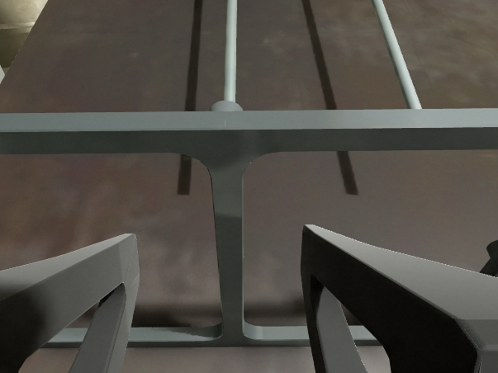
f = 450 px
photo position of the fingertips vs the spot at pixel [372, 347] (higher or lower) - Higher.
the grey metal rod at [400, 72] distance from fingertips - 25.8 cm.
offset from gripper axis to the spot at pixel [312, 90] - 7.8 cm right and 2.2 cm down.
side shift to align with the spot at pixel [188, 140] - 1.0 cm left.
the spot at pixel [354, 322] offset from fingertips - 7.8 cm right, 12.6 cm down and 12.2 cm forward.
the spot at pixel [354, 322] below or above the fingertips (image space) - Below.
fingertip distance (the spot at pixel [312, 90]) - 34.1 cm.
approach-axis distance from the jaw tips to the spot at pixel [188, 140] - 3.1 cm.
